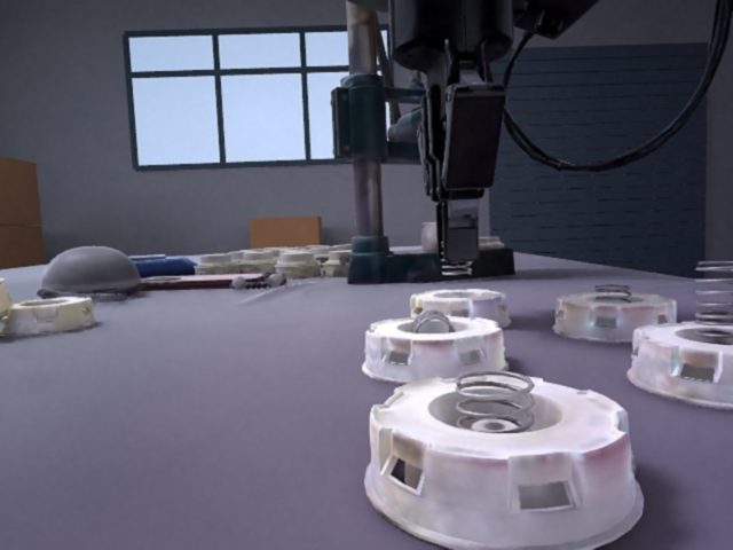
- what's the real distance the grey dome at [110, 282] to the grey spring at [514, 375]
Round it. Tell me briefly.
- Estimated: 20 inches.
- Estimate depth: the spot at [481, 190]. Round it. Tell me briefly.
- It's roughly 13 inches from the lens.
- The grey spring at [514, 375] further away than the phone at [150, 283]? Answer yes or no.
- No.
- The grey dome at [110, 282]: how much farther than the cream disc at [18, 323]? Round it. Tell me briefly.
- 7 inches.
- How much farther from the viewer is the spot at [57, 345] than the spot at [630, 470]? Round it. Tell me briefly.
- Looks like 8 inches.
